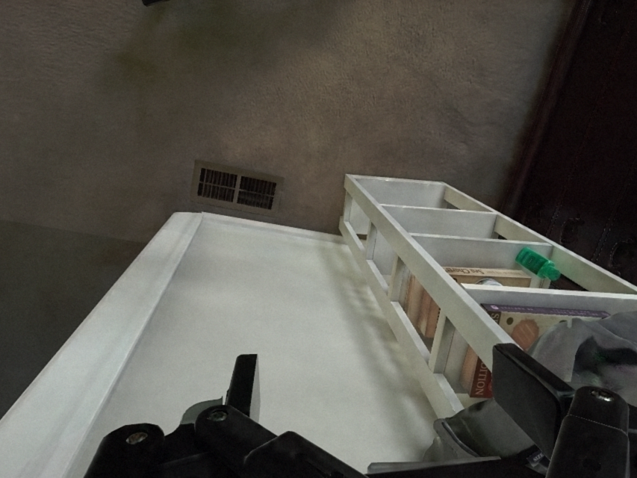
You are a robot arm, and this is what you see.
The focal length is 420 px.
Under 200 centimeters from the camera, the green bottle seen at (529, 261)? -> yes
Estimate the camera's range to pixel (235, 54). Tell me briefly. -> 123 centimeters or so.
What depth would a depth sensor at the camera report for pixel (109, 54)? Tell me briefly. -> About 119 centimeters.
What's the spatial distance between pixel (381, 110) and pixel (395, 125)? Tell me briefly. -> About 6 centimeters.
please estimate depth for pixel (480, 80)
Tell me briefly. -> Depth: 134 centimeters.
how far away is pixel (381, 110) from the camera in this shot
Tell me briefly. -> Looks like 133 centimeters.
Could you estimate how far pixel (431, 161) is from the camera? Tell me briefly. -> The camera is 140 centimeters from pixel (431, 161).
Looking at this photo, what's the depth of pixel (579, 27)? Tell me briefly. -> 121 centimeters or so.
